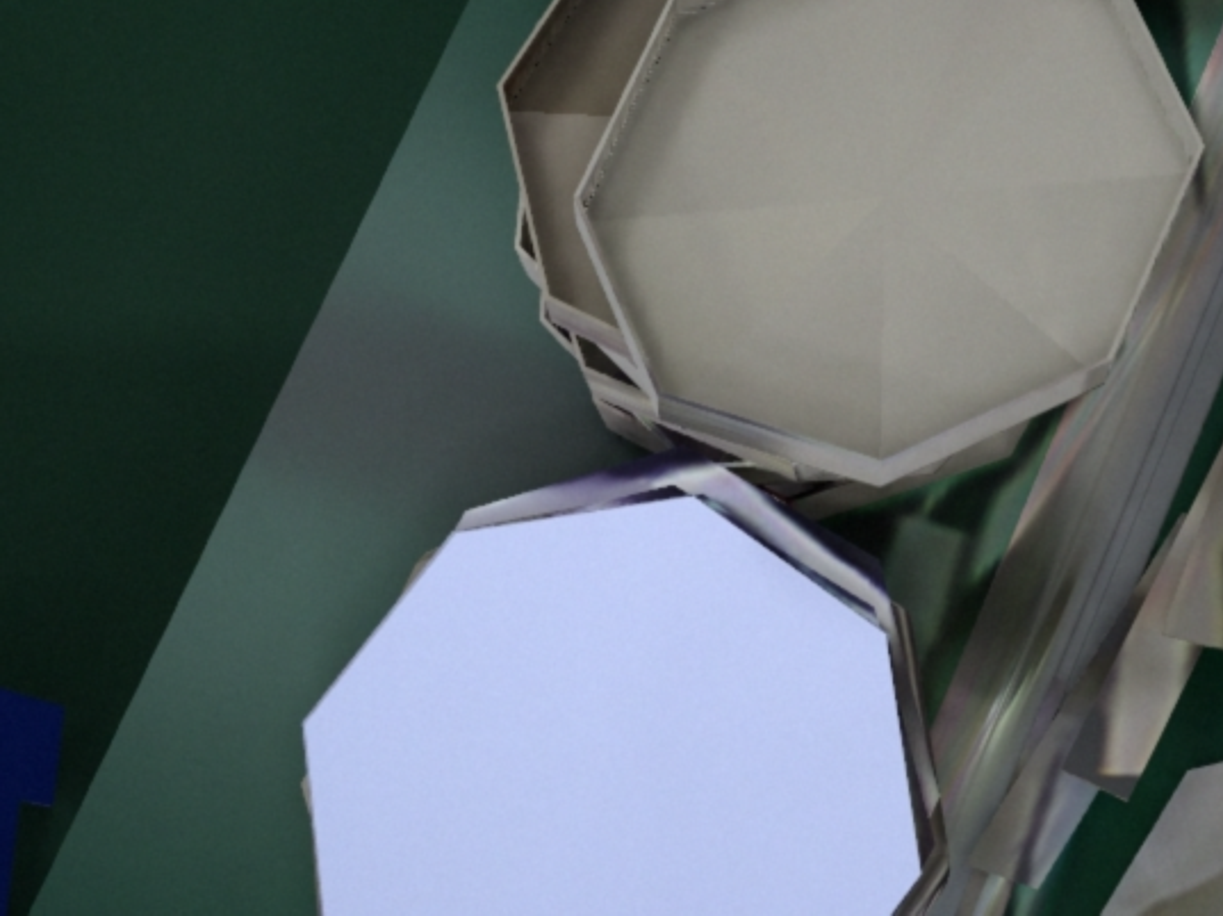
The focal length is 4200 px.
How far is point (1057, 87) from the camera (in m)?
2.448
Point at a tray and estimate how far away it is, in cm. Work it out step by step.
Location: (784, 181)
Edges: (613, 312), (1165, 64)
Span in pixels = √((1165 − 613)² + (312 − 64)²) = 605 px
Physical span ≈ 34.9 cm
Depth = focal length × physical span ÷ span in pixels = 4200 × 34.9 ÷ 605 = 242.3 cm
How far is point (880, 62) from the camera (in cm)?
246.2
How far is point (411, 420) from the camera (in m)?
2.666
